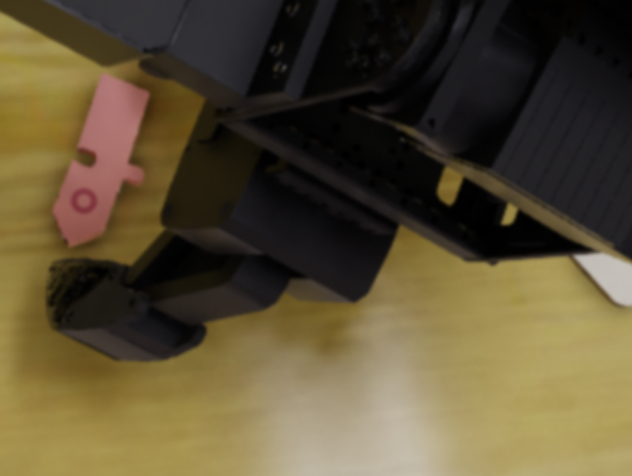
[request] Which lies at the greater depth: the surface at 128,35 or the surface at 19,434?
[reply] surface at 19,434
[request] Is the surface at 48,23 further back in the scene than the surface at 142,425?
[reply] No.
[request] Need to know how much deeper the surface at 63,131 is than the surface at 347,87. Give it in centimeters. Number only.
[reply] 26.5
